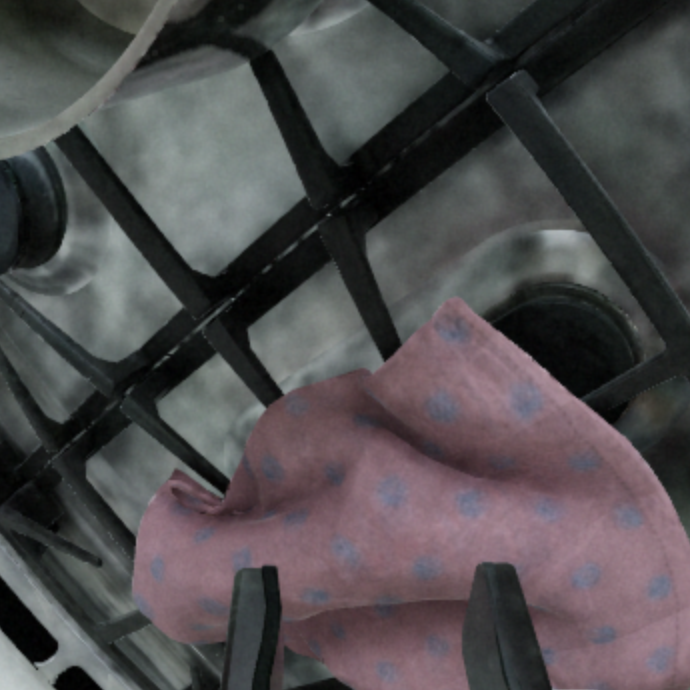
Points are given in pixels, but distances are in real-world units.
Distance between point (x=635, y=375) and point (x=547, y=539) please
Use a full sentence. Taking depth into account, point (x=635, y=375) and point (x=547, y=539) are 0.070 metres apart.
Which of point (x=57, y=615) and point (x=209, y=501) is at the front, depth-wise? Use a full sentence. Comparing how far point (x=57, y=615) and point (x=209, y=501) are from the camera, the nearer is point (x=209, y=501).
How far does the camera sit from point (x=435, y=613)? Tell me briefly. The distance between the lens and point (x=435, y=613) is 0.314 metres.
depth from camera for point (x=635, y=375)
Tell me briefly. The distance between the lens and point (x=635, y=375) is 0.242 metres.
Estimate the camera's range to point (x=41, y=537). Tell me briefly. Point (x=41, y=537) appears at a camera distance of 0.433 metres.
Can you tell how far point (x=685, y=171) is from the camera? Use a full sentence. From the viewpoint of this photo, point (x=685, y=171) is 0.276 metres away.
